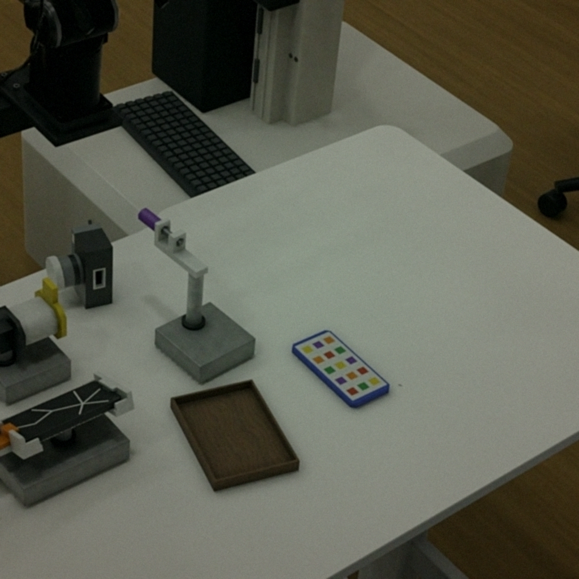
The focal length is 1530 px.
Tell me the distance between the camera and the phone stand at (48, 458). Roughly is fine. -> The phone stand at (48, 458) sits about 1.6 m away.
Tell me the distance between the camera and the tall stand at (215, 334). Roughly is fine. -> The tall stand at (215, 334) sits about 1.8 m away.
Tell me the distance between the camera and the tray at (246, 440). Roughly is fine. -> The tray at (246, 440) sits about 1.7 m away.
